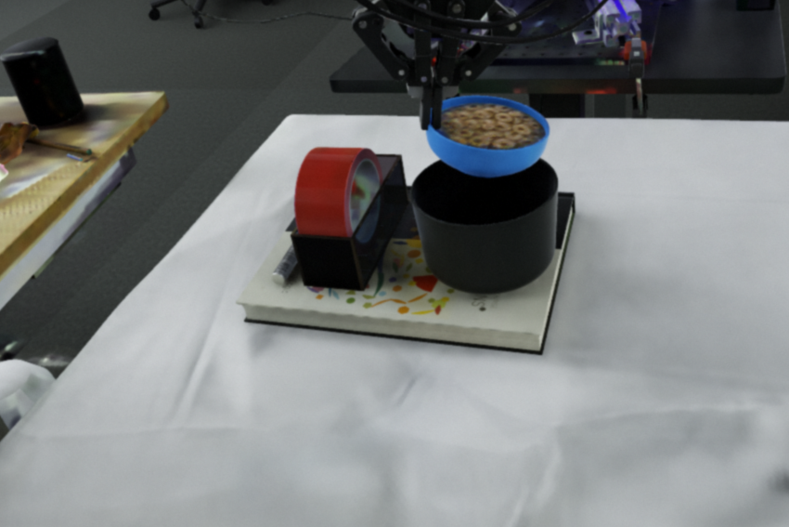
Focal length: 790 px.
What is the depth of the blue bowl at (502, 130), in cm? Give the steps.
Actual size: about 9.6 cm
Opposite edges: (428, 125), (545, 148)
Size in the image = sqrt((545 - 428)^2 + (148 - 125)^2) = 119 px
Distance = focal length * actual size / size in the image = 790 * 9.6 / 119 = 63.7 cm
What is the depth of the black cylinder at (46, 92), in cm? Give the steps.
Actual size: about 11.6 cm
Opposite edges: (25, 40), (59, 123)
Size in the image = sqrt((59 - 25)^2 + (123 - 40)^2) = 90 px
Distance = focal length * actual size / size in the image = 790 * 11.6 / 90 = 101.8 cm
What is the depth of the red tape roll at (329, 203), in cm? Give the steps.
Actual size: about 8.1 cm
Opposite edges: (337, 236), (339, 147)
Size in the image = sqrt((339 - 337)^2 + (236 - 147)^2) = 89 px
Distance = focal length * actual size / size in the image = 790 * 8.1 / 89 = 71.9 cm
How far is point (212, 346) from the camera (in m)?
0.73
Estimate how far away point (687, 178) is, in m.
0.83
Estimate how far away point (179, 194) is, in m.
2.47
